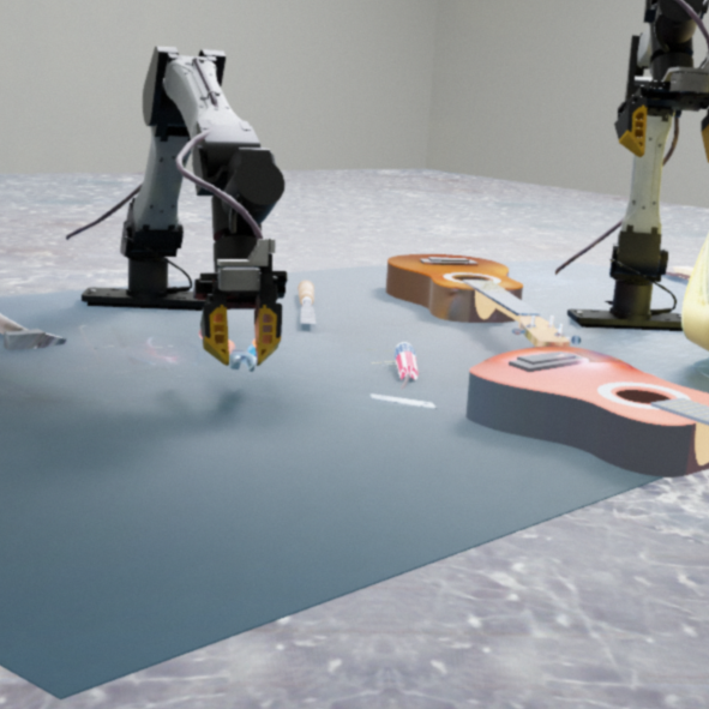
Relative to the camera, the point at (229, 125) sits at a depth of 1.2 m.
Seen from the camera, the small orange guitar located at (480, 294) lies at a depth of 1.6 m.
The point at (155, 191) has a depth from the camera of 1.5 m.
